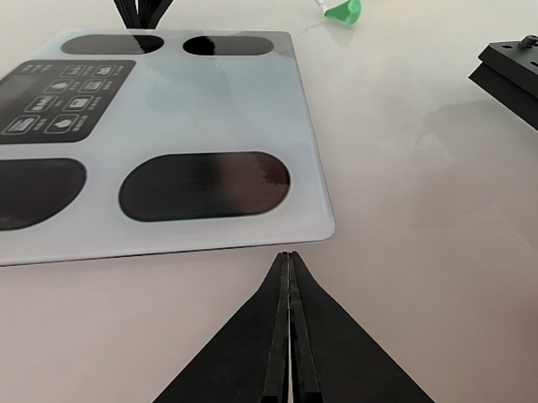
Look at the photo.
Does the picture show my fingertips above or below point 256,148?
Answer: below
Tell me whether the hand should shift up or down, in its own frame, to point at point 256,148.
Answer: up
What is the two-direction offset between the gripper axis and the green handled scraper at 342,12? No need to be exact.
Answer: right by 9 cm, up by 23 cm
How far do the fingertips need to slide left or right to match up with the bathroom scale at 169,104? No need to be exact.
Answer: left by 9 cm
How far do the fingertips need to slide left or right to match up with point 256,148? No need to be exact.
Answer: left by 2 cm
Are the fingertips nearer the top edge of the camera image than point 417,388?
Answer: yes
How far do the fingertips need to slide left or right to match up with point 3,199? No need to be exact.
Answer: left by 16 cm
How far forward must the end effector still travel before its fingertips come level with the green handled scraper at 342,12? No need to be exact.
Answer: 27 cm
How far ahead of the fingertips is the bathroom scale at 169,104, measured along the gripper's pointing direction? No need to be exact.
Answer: 8 cm
